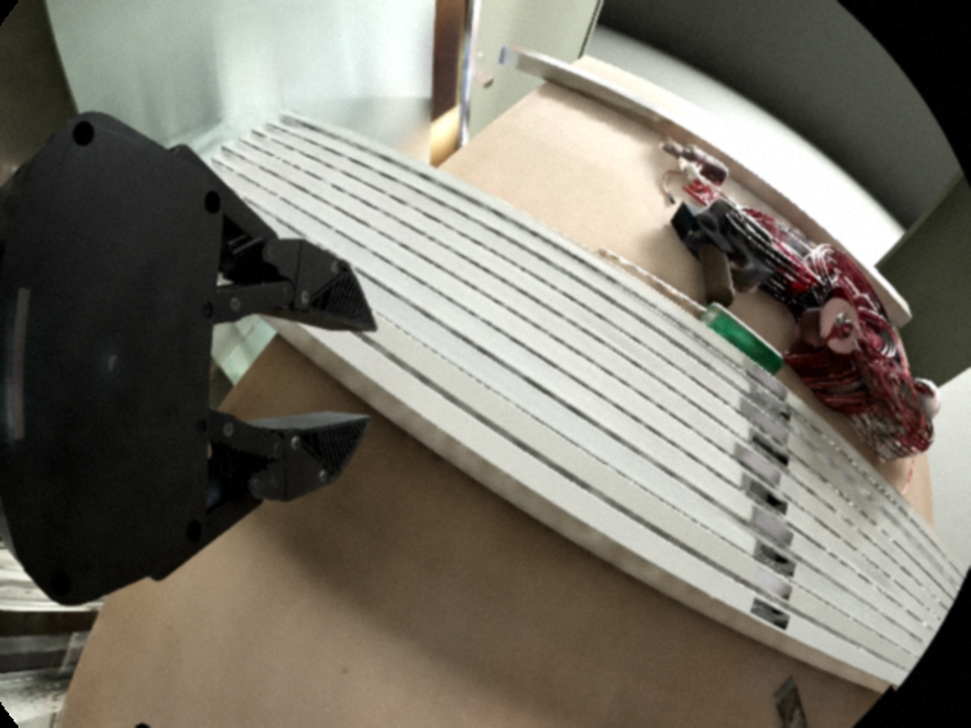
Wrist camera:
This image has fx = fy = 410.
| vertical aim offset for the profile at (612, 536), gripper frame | down by 4.1 inches |
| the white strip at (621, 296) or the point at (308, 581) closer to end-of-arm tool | the point at (308, 581) |
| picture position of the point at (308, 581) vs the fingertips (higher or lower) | lower |
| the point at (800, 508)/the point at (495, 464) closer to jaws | the point at (495, 464) |
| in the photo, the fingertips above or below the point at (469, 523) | above |
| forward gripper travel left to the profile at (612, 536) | 2.4 inches |
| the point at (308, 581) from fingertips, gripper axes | left by 2.1 inches / down by 5.4 inches / forward by 1.0 inches |
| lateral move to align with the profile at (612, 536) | right by 5.6 inches |
